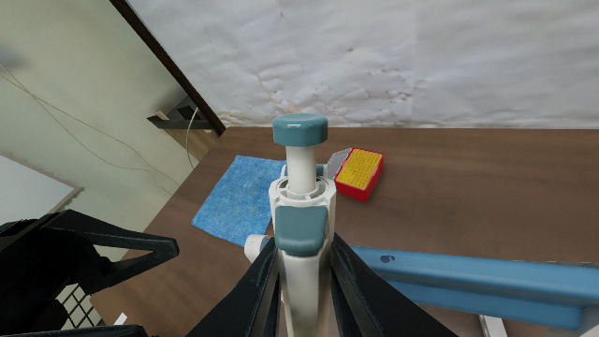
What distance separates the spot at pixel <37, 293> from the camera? 12.5 centimeters
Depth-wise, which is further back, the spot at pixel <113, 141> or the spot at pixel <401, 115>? the spot at pixel <113, 141>
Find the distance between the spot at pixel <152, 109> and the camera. 142.2 centimeters
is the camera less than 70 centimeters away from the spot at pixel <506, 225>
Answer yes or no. yes
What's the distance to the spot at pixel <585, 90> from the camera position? 39.7 centimeters
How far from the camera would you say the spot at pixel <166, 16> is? 62.3 centimeters
